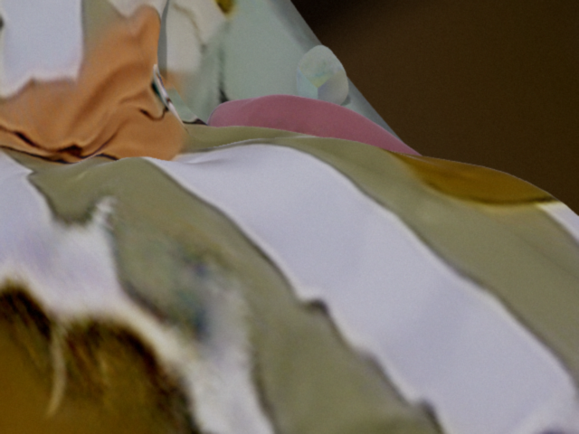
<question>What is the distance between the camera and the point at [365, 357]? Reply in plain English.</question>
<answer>Roughly 49.5cm.</answer>
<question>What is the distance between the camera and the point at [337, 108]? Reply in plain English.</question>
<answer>Roughly 65.8cm.</answer>
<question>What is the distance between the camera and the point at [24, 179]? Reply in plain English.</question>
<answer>Roughly 61.1cm.</answer>
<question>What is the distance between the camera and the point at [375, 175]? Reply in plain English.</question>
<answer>Roughly 55.5cm.</answer>
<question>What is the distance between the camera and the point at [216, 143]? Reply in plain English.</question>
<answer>Roughly 63.1cm.</answer>
